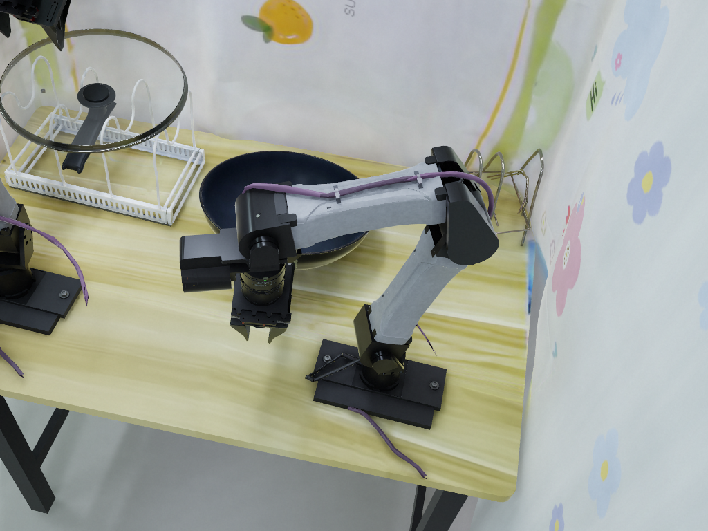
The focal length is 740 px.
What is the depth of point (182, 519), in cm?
174.9
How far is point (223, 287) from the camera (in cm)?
90.2
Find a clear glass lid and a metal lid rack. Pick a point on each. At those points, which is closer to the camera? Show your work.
Clear glass lid: pixel (102, 87), depth ≈ 126.7 cm
Metal lid rack: pixel (467, 161), depth ≈ 139.8 cm
Comparison: 126.7 < 139.8
Answer: clear glass lid
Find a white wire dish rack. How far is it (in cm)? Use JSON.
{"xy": [189, 152], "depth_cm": 144.7}
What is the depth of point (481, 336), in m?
1.271
